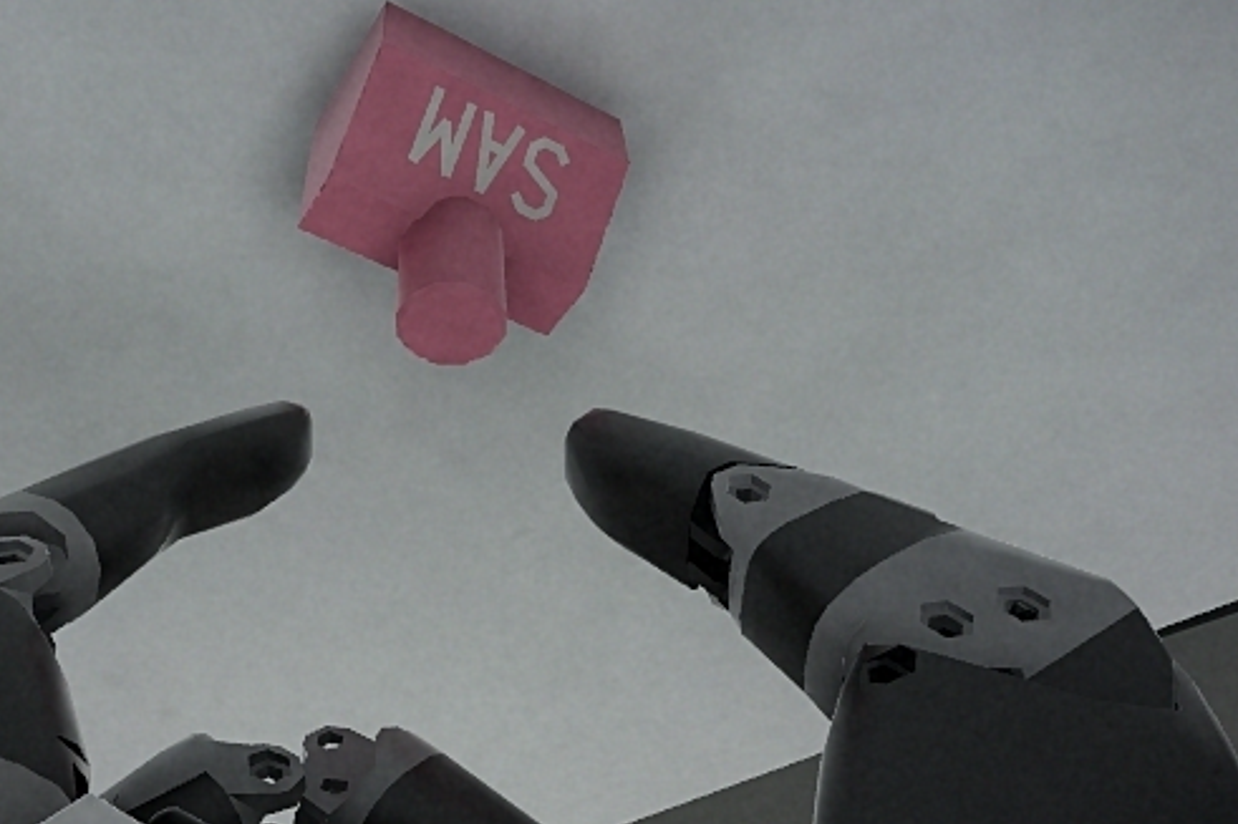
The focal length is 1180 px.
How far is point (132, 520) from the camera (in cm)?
11.3
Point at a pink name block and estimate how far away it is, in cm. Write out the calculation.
Pixel: (417, 117)
Endpoints: (312, 132), (589, 274)
Apparent size = √((589 - 312)² + (274 - 132)²) = 311 px
True size ≈ 4.5 cm
Distance = focal length · true size / apparent size = 1180 · 4.5 / 311 = 17.1 cm
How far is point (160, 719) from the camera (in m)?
0.289
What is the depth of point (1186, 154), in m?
0.183
